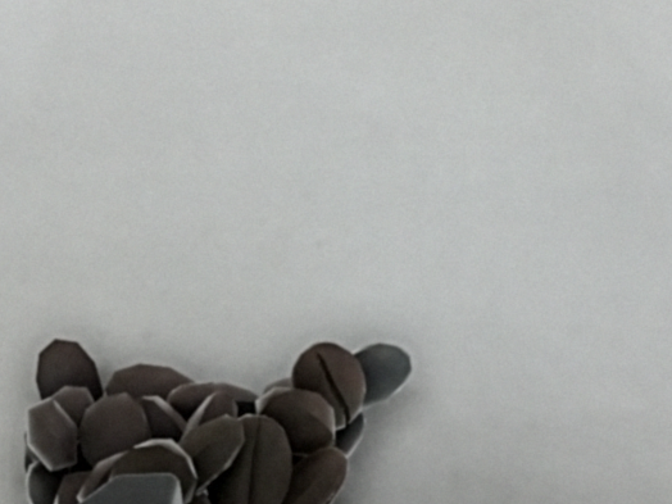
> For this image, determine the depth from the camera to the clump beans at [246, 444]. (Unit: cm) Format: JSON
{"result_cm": 15.0}
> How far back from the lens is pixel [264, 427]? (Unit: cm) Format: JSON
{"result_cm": 15.1}
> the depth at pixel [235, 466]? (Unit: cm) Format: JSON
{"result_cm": 15.0}
